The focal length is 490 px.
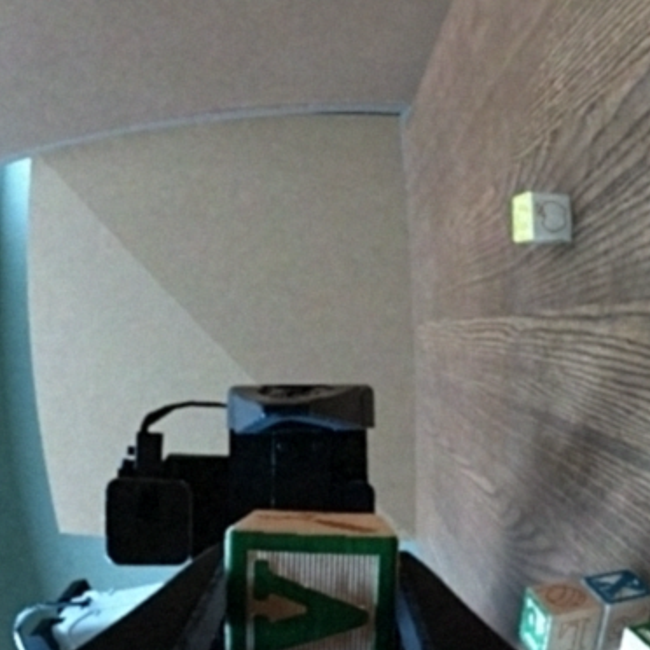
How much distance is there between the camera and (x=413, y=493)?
2.882 feet

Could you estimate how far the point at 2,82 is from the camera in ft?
1.805

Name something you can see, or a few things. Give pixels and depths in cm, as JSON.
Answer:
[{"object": "alphabet block", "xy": [285, 563], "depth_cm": 7.4}]

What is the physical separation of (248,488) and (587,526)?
204mm

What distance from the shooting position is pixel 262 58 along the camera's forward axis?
63.7 centimetres

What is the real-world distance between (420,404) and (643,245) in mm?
664

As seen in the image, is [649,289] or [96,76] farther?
[96,76]

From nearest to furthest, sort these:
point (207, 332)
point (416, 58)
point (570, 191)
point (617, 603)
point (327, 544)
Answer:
1. point (327, 544)
2. point (617, 603)
3. point (570, 191)
4. point (416, 58)
5. point (207, 332)

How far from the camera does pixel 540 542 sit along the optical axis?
12.38 inches

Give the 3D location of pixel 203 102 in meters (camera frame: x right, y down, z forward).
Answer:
(-0.207, -0.390, 0.772)

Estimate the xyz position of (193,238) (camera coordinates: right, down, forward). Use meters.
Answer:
(-0.249, -0.169, 0.899)

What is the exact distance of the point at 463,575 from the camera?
52.0cm

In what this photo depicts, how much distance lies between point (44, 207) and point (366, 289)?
0.695 meters

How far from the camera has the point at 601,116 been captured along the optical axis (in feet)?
0.751

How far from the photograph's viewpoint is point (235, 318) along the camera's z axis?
2.923 feet

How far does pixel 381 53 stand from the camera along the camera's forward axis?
631 millimetres

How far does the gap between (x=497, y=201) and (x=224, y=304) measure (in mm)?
588
